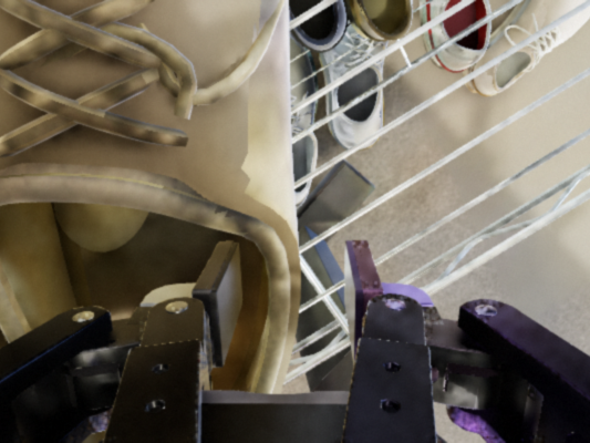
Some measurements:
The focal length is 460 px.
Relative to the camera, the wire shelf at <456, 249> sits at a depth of 0.264m.
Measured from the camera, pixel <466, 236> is 0.923m away.
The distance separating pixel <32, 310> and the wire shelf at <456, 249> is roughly 0.212m.
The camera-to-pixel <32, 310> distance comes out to 0.145m.
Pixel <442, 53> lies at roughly 0.734m from the camera.
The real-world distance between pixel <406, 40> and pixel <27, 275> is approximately 0.171m.
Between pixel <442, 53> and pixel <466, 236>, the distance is 0.374m.
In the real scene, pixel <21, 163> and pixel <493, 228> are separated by 0.239m, point to point.
